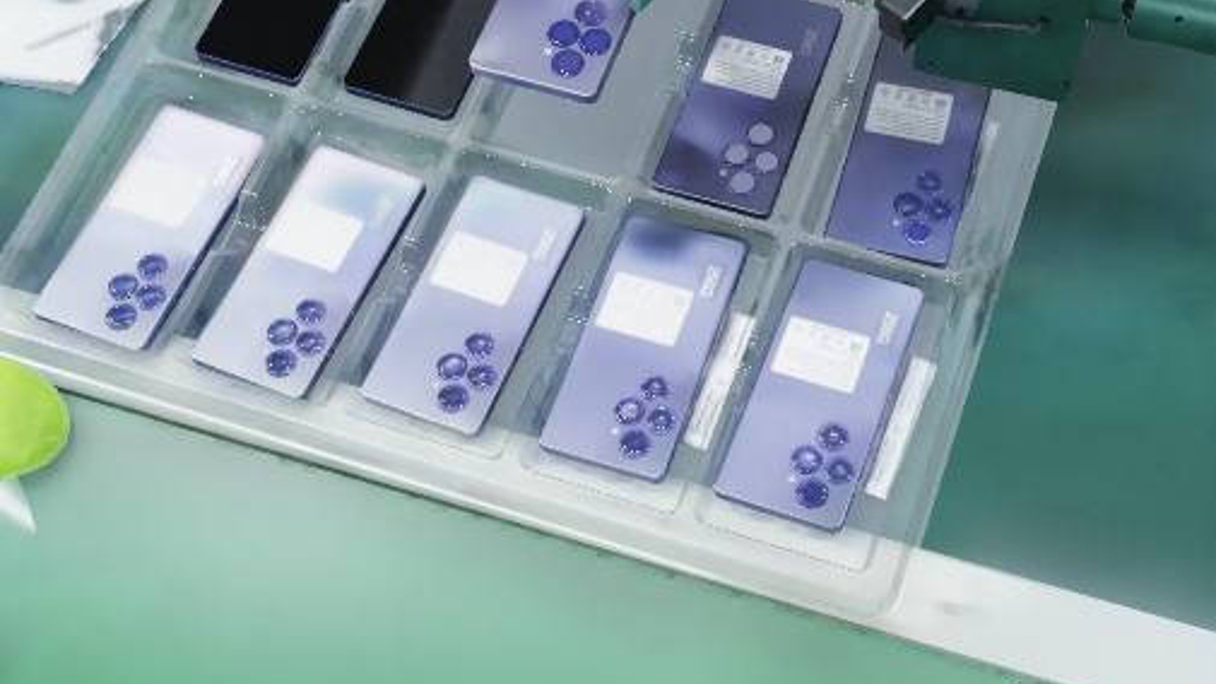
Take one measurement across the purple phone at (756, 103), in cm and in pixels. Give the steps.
True span ≈ 8.0 cm
Edge pixels: (693, 79), (806, 122)
Apparent span = √((806 - 693)² + (122 - 79)²) = 121 px
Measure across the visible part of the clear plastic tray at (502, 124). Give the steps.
True span ≈ 58.8 cm
Edge pixels: (113, 63), (984, 336)
Apparent span = √((984 - 113)² + (336 - 63)²) = 913 px
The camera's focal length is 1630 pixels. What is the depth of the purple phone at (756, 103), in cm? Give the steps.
Distance = focal length · true span / apparent span = 1630 · 8.0 / 121 = 107.8 cm
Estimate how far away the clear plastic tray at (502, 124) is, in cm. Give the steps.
Distance = focal length · true span / apparent span = 1630 · 58.8 / 913 = 105.0 cm
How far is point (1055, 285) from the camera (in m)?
0.995
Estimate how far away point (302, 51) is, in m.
1.068
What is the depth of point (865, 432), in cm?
94.3
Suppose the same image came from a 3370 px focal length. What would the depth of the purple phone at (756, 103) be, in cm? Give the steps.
Distance = focal length · true span / apparent span = 3370 · 8.0 / 121 = 222.8 cm
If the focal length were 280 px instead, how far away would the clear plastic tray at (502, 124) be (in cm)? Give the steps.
Distance = focal length · true span / apparent span = 280 · 58.8 / 913 = 18.0 cm
